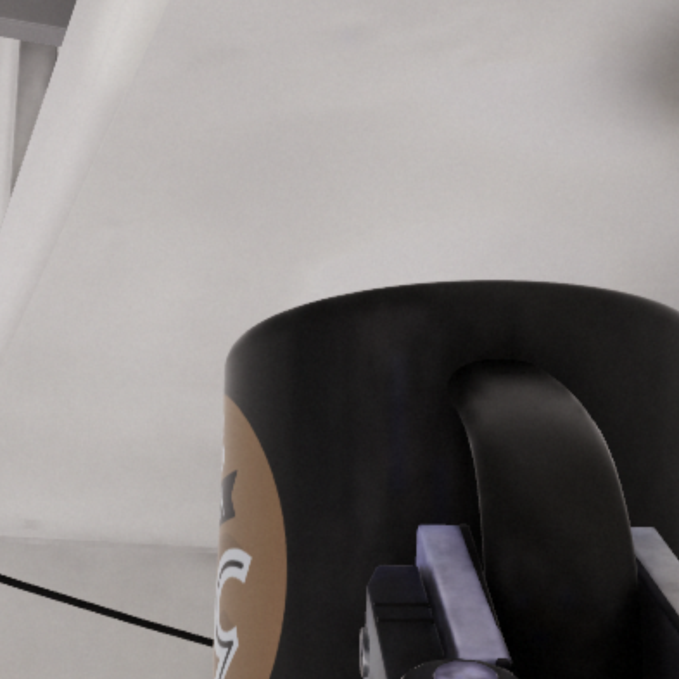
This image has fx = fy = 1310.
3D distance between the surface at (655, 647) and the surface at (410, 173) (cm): 27.9
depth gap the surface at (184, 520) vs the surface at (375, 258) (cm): 57.2
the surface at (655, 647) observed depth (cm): 14.3
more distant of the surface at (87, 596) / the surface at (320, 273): surface at (87, 596)
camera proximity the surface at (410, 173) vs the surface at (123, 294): surface at (410, 173)
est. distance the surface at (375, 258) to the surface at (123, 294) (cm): 10.5
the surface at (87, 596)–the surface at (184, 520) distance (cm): 16.1
